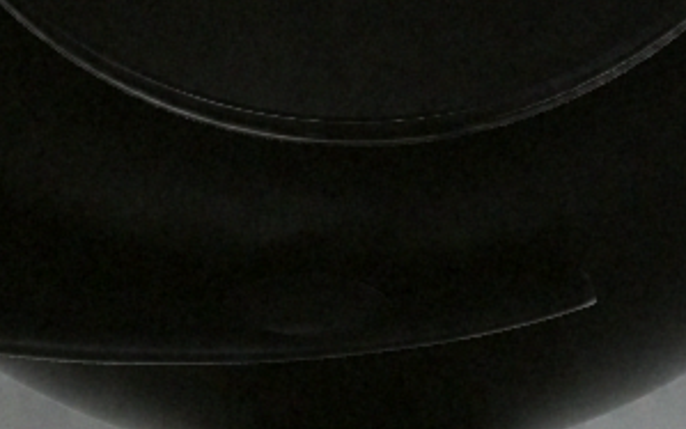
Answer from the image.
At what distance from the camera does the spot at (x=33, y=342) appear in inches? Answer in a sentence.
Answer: As far as I can tell, the spot at (x=33, y=342) is 2.8 inches from the camera.
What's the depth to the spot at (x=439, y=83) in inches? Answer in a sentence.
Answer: The camera is separated from the spot at (x=439, y=83) by 2.9 inches.
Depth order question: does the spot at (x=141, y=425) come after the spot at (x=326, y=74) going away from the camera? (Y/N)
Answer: Y
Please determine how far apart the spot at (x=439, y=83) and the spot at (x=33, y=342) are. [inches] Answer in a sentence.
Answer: Going straight from the spot at (x=439, y=83) to the spot at (x=33, y=342) covers 1.3 inches.
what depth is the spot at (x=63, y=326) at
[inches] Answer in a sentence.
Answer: The estimated depth of the spot at (x=63, y=326) from the camera is 2.8 inches.
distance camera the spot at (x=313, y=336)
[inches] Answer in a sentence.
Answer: The spot at (x=313, y=336) is at a depth of 2.9 inches.
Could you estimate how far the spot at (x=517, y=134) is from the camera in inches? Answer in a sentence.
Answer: In this image, the depth of the spot at (x=517, y=134) is roughly 3.1 inches.
